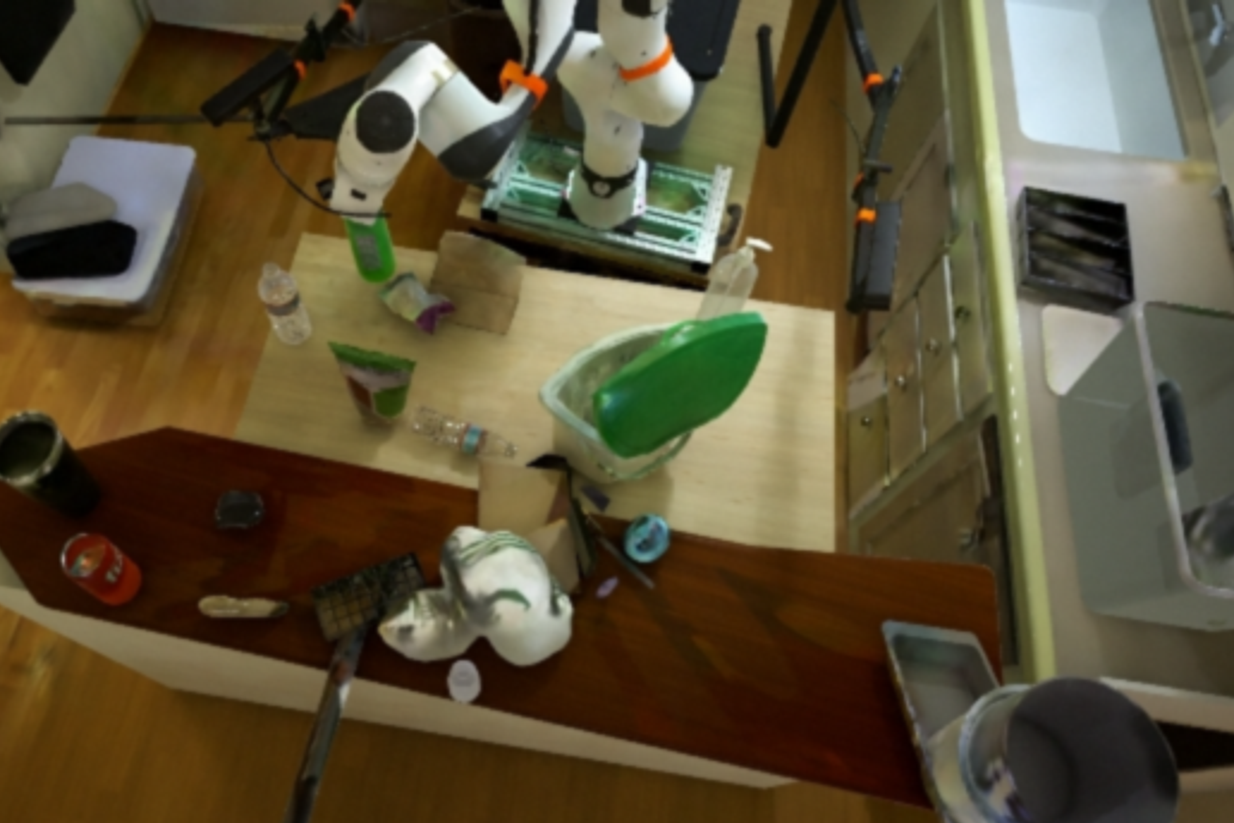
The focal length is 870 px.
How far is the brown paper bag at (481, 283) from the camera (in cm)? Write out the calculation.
Real span ≈ 17.0 cm
Edge pixels: (433, 271), (518, 293)
Apparent span = √((518 - 433)² + (293 - 271)²) = 88 px
Distance from the camera = focal length × real span / apparent span = 870 × 17.0 / 88 = 168.1 cm
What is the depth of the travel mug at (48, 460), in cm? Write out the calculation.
Real span ≈ 9.4 cm
Edge pixels: (28, 494), (64, 435)
Apparent span = √((64 - 28)² + (494 - 435)²) = 69 px
Distance from the camera = focal length × real span / apparent span = 870 × 9.4 / 69 = 118.5 cm
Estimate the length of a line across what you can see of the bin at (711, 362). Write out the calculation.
Real span ≈ 21.8 cm
Edge pixels: (626, 327), (688, 439)
Apparent span = √((688 - 626)² + (439 - 327)²) = 128 px
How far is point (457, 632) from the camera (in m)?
1.182
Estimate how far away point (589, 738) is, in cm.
179.6
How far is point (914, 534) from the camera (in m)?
2.001
